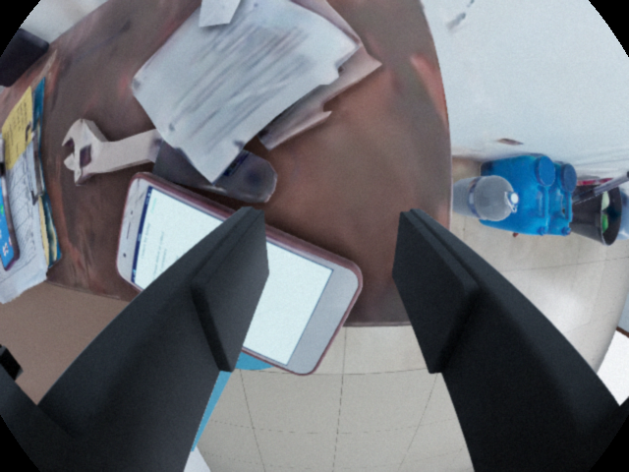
[request] how far sideways is the spot at pixel (x=270, y=282) from the tool tip
A. left by 1.2 in
B. right by 1.2 in
[reply] A
[request] Check: the silver adjustable wrench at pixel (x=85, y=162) lies to the left of the end effector?
A. No
B. Yes
[reply] B
[request] How would the gripper need to translate, in its own coordinates, for its tips to touch the crumpled paper slips near (x=262, y=74)?
A. left by 1.4 in, then down by 2.7 in, then forward by 2.6 in
B. right by 1.4 in, then up by 2.7 in, then forward by 2.6 in
C. right by 1.4 in, then down by 2.7 in, then forward by 2.6 in
D. left by 1.4 in, then up by 2.7 in, then forward by 2.6 in
[reply] D
[request] Compared with the jaws, is the clipboard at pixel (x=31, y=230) on the left or the right?
A. right
B. left
[reply] B
[request] From where this photo was taken, how far away is the clipboard?
A. 5.5 in
B. 2.8 in
[reply] A
[request] To get my fingers lined up with the spot at pixel (x=308, y=246), which way and how far do I move sideways?
[reply] left by 0.4 in
[request] Give the sideways, vertical and forward/back distances from the fingertips to the spot at pixel (x=323, y=101).
A. left by 0.1 in, then up by 2.0 in, then forward by 2.5 in
B. left by 0.1 in, then down by 2.0 in, then forward by 2.5 in
[reply] A
